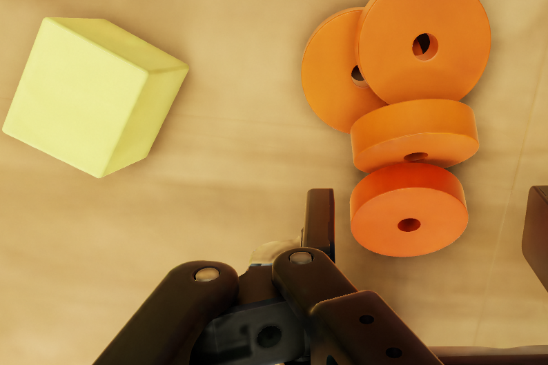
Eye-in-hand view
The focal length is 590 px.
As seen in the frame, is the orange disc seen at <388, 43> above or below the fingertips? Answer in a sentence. In the frame, the orange disc seen at <388, 43> is above the fingertips.
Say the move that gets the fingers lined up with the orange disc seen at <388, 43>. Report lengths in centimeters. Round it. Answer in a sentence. You point straight at the orange disc seen at <388, 43> after moving 1cm left and 5cm up.
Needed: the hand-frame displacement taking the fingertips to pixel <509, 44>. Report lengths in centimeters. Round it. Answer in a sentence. The move that takes the tool tip to pixel <509, 44>, in its own frame, is 3cm right, 4cm up and 3cm forward.
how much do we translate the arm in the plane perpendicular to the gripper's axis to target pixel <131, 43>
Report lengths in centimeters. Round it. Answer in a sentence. For the TCP to aim directly at pixel <131, 43>, the required in-plane correction is 8cm left and 5cm up.
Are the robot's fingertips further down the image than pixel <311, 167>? Yes.
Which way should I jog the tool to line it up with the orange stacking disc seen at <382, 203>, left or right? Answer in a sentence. To bring the tool in line with the orange stacking disc seen at <382, 203>, nudge it left.
